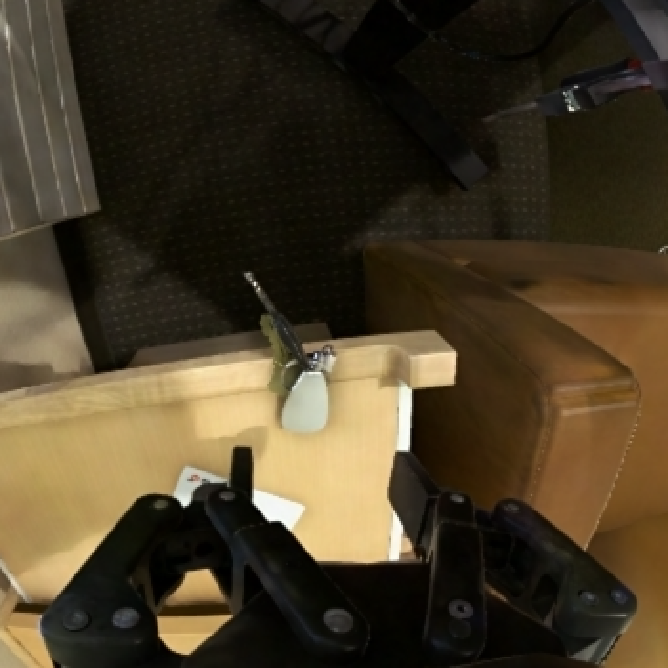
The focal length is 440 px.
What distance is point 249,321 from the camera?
93.8 centimetres

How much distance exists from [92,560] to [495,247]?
0.852 meters

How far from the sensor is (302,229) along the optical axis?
89.1 centimetres

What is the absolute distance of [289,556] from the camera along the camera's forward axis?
83 millimetres

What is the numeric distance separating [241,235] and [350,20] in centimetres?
52.6

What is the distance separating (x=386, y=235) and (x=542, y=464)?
701mm

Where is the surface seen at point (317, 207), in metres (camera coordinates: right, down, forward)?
(-0.026, -0.262, 0.881)

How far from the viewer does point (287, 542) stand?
87 mm

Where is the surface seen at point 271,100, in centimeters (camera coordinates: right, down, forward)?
(-10.0, -47.3, 79.1)

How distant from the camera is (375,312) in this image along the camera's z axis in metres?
0.799

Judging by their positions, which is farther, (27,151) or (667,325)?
(667,325)

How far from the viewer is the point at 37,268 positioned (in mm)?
622

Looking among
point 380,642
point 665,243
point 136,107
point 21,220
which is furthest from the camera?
point 665,243

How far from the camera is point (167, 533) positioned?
0.311 feet

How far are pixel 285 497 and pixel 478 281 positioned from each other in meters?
0.380

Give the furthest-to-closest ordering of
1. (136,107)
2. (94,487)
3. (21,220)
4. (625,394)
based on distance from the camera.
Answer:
1. (136,107)
2. (21,220)
3. (625,394)
4. (94,487)

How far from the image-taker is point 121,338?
0.897m

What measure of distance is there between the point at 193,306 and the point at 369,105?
56.5cm

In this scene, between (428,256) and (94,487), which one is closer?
(94,487)

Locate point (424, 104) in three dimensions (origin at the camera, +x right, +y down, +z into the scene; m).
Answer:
(0.189, -0.451, 0.771)

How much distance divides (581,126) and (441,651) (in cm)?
119.2

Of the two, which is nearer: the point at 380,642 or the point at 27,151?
the point at 380,642

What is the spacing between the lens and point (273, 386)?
0.773 feet
